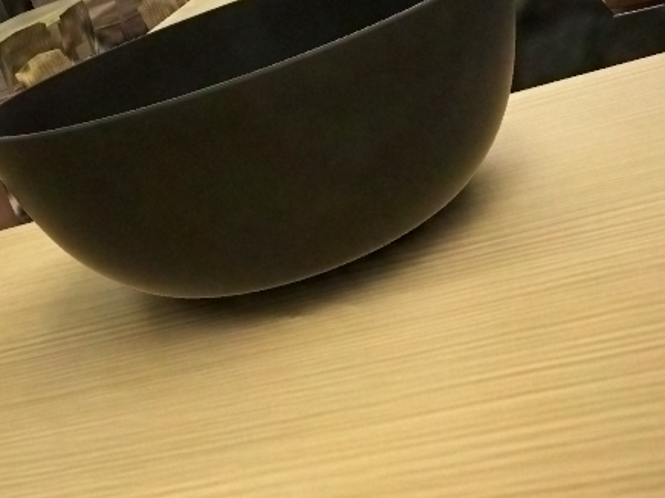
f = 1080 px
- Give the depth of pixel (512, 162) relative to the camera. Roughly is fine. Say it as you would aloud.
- Thirty-five centimetres.
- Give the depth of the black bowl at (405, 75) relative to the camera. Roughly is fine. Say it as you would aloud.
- Twenty-seven centimetres.
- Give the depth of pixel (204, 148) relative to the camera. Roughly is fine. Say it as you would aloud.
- Twenty-six centimetres.
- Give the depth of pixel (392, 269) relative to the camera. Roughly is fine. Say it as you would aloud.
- Thirty centimetres.
